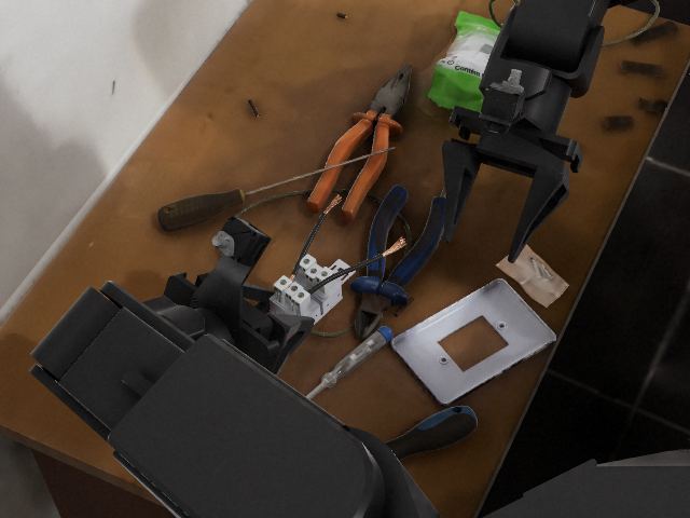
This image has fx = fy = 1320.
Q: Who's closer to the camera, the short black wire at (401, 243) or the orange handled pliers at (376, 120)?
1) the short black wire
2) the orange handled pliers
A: 1) the short black wire
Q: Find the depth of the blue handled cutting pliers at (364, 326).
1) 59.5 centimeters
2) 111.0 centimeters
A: 2) 111.0 centimeters
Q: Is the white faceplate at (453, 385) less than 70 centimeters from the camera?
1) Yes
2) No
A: 2) No
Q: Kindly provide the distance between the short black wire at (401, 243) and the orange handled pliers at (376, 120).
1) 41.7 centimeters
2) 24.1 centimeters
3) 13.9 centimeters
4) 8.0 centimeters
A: 2) 24.1 centimeters
